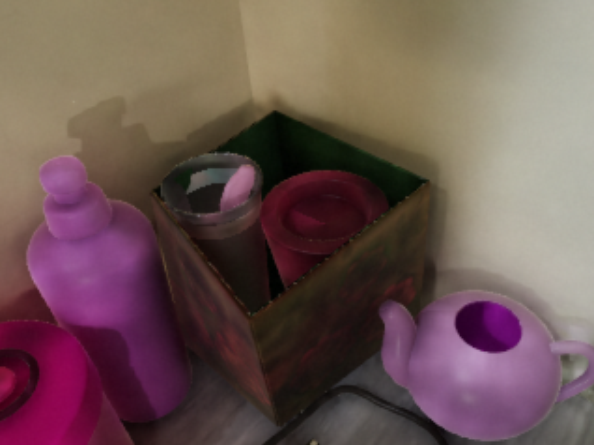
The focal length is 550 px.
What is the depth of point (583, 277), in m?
0.304
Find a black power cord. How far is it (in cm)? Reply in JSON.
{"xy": [284, 434], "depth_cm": 30.9}
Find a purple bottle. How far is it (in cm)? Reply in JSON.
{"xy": [139, 363], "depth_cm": 30.4}
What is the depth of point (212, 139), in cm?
36.7
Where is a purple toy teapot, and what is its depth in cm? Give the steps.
Location: (456, 373)
Endpoints: (379, 306), (552, 406)
Size in pixels = √((552 - 379)² + (406 - 306)²) = 200 px
True size ≈ 10.5 cm
Depth = focal length × true size / size in pixels = 550 × 10.5 / 200 = 28.9 cm
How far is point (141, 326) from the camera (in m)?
0.289
